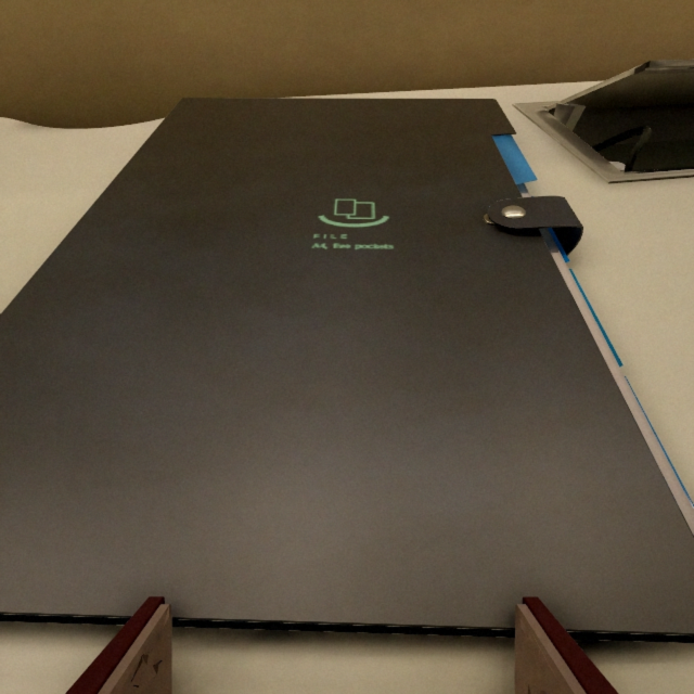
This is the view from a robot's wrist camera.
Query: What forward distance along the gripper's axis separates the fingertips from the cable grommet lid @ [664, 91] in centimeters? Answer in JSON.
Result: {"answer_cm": 21}
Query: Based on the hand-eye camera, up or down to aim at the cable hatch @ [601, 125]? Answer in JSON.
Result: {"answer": "up"}
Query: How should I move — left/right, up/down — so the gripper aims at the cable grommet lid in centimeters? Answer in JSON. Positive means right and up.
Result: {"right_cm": 23, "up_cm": 25}
